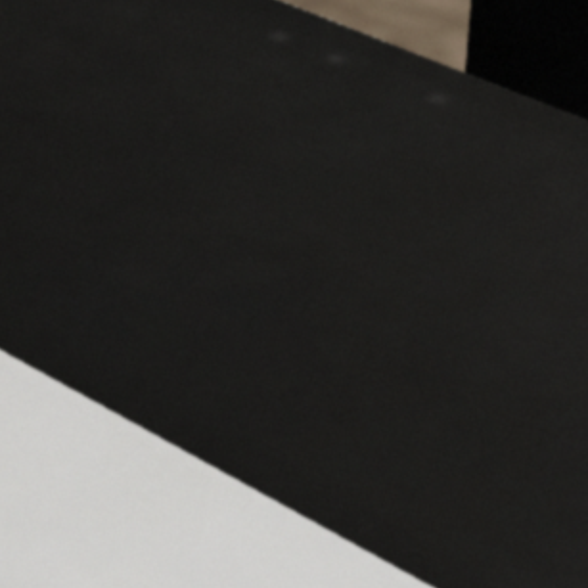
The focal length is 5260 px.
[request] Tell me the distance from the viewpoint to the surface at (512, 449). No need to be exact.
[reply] The surface at (512, 449) has a depth from the camera of 0.63 metres.
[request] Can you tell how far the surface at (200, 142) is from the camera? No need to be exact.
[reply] The surface at (200, 142) is at a depth of 0.68 metres.
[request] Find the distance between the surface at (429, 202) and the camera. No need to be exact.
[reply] The distance from the camera to the surface at (429, 202) is 0.68 metres.
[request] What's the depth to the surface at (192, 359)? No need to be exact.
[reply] From the viewpoint of this photo, the surface at (192, 359) is 0.64 metres away.
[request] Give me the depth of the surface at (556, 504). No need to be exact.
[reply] The camera sees the surface at (556, 504) at a depth of 0.62 metres.
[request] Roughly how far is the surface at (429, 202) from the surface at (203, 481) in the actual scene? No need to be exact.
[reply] The estimated distance from the surface at (203, 481) to the surface at (429, 202) is 0.08 metres.
